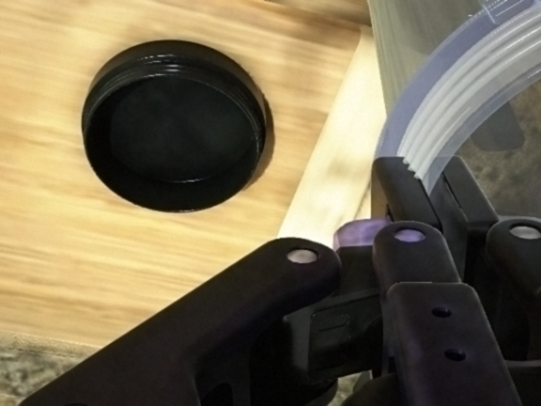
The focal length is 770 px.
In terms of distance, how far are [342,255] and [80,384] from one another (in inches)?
2.18

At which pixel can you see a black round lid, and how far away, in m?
(158,149), 0.425 m

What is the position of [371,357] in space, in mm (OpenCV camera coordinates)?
(17, 25, 127)

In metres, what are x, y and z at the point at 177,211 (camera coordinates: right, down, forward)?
(-0.051, 0.005, 0.423)

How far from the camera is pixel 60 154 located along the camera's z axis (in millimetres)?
429

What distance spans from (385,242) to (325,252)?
0.010 metres

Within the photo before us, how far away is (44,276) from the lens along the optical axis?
1.631 ft

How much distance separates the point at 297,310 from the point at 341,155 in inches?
12.61

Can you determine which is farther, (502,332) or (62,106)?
(62,106)

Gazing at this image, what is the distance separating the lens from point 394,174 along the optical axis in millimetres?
158

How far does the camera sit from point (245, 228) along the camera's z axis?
1.548 feet

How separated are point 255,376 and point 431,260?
0.034m

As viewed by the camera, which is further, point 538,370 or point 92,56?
point 92,56

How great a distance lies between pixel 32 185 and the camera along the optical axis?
1.458 ft

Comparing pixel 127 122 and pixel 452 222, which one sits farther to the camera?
pixel 127 122

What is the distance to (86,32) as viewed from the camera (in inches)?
14.89

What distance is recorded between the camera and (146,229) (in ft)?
1.544

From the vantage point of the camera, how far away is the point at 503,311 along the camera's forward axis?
0.130 meters
